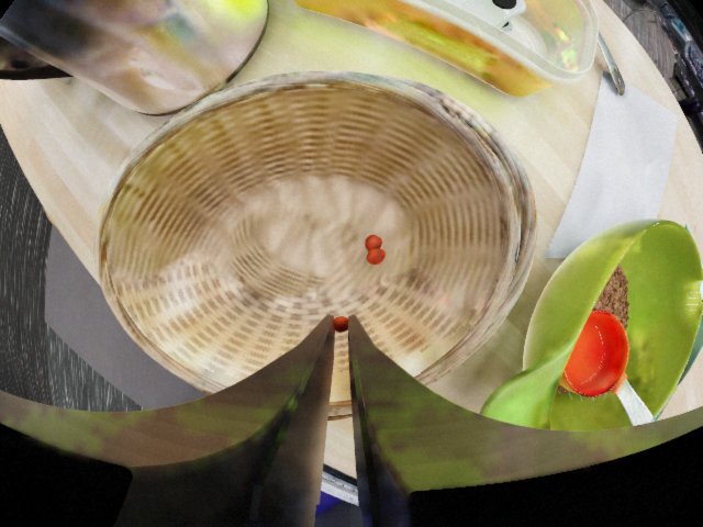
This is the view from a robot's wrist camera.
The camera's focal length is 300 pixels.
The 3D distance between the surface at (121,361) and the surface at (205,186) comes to 180 centimeters.
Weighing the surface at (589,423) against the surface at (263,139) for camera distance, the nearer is the surface at (263,139).
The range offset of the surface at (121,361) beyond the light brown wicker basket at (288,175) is 113 centimeters.
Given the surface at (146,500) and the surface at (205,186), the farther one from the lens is the surface at (205,186).
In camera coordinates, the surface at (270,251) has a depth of 16 centimeters.
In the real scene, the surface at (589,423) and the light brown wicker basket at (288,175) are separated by 31 centimeters, point to point.
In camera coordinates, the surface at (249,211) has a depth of 16 centimeters.
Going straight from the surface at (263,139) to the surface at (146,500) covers 14 centimeters.
